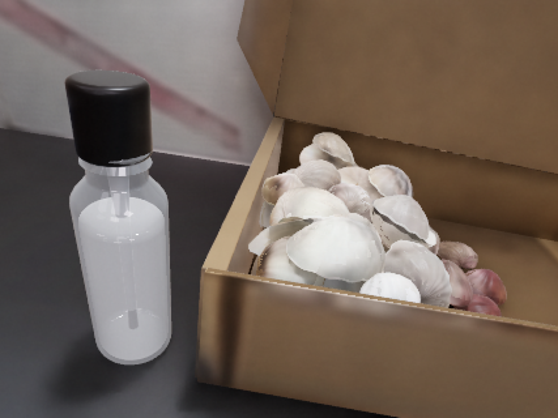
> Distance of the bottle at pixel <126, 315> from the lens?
0.096 m
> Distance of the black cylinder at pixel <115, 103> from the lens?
0.071 m
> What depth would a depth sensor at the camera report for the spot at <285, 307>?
0.087 m
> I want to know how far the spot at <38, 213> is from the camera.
0.163 m
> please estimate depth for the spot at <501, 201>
0.195 m
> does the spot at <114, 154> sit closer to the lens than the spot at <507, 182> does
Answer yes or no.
yes
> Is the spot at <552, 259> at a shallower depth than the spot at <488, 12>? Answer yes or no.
no
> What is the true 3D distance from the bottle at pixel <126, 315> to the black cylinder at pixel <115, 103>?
0.055 m
